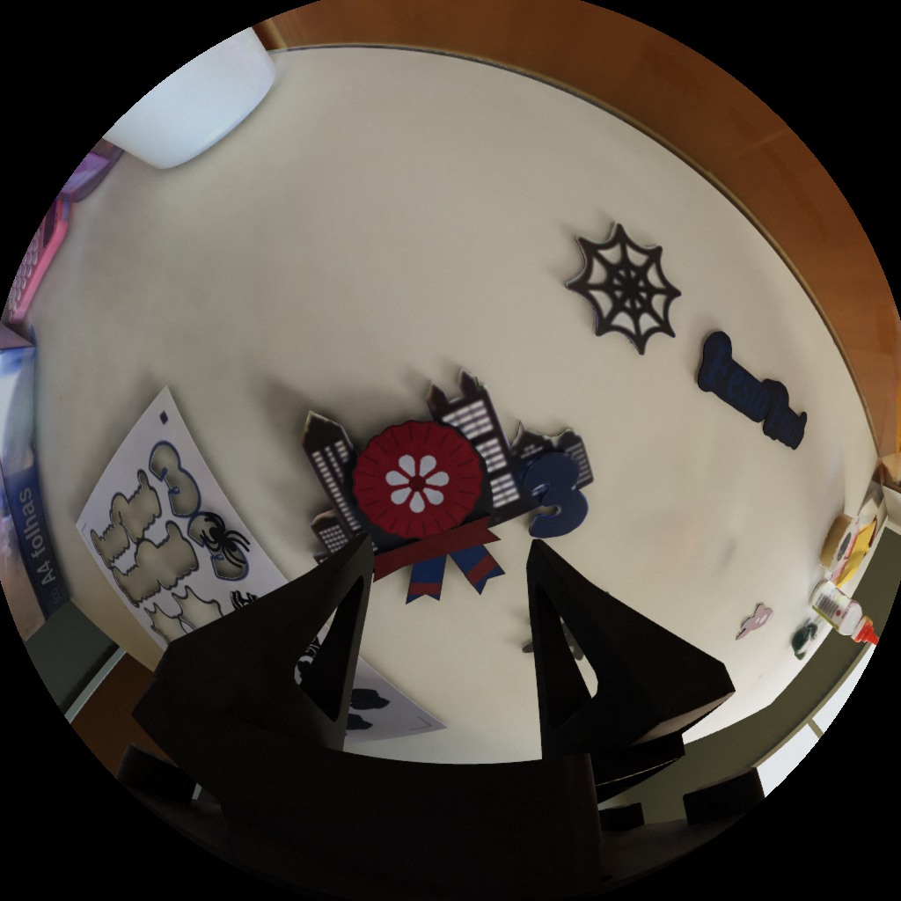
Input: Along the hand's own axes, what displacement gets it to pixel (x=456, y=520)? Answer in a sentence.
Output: It's 0.2 cm to the right, 1.1 cm down and 3.0 cm forward.
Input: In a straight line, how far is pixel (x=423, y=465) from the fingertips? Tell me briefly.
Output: 3.9 cm away.
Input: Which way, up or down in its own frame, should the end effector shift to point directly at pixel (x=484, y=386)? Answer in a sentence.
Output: In the end effector's frame, pointing straight at pixel (x=484, y=386) requires the gripper to move up.
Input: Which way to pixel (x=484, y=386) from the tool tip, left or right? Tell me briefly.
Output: right
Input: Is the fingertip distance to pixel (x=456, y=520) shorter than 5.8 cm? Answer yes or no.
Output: Yes
